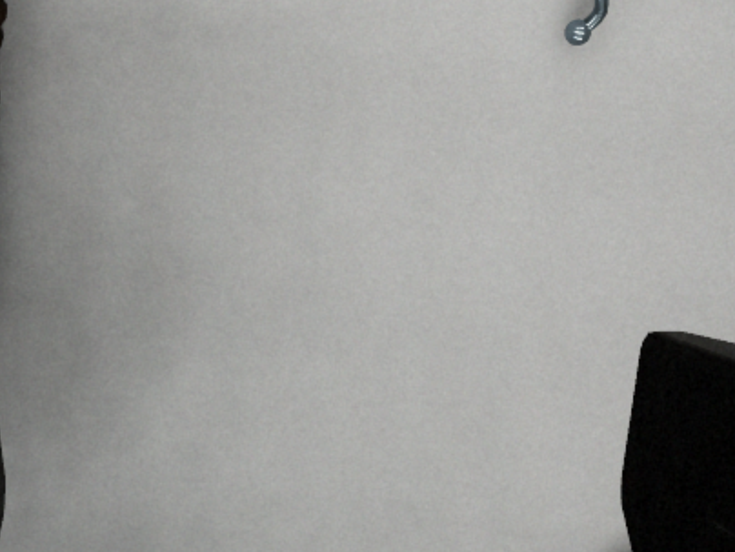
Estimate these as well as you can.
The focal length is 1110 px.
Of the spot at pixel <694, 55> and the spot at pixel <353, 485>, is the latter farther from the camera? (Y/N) Y
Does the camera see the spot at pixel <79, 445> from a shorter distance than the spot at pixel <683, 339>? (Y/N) N
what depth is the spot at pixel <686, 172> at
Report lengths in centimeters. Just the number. 23.9
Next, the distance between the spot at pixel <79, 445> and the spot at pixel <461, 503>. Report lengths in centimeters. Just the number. 9.3
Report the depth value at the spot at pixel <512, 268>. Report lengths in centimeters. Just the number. 24.6
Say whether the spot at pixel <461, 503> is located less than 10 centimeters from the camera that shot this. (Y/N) N
